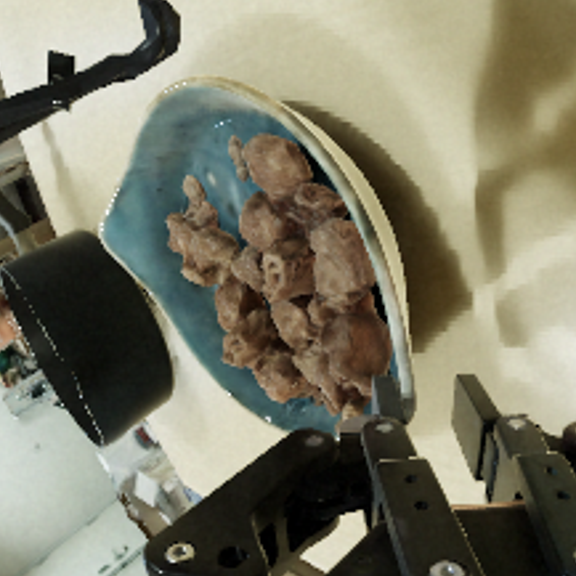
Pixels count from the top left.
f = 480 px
Which one is more in the foreground, the spot at column 314, row 556 or the spot at column 351, row 274?
Answer:
Looks like the spot at column 351, row 274.
Would you say the black pot at column 70, row 322 lies more than 20 cm from where the camera is?
Answer:
yes
When you look at this photo, can you tell me which of the two, the spot at column 41, row 3 or the spot at column 447, row 479, is positioned farther away from the camera that took it?
Answer:
The spot at column 41, row 3 is farther.
